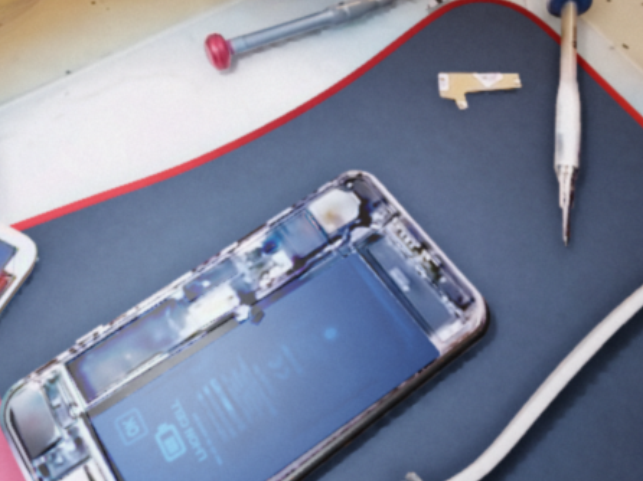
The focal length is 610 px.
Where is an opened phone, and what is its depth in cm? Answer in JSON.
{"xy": [165, 403], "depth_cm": 19.9}
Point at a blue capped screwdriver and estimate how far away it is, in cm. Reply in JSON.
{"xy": [567, 170], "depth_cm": 23.5}
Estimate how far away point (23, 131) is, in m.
0.255
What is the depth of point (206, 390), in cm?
20.1
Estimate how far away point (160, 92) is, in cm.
26.3
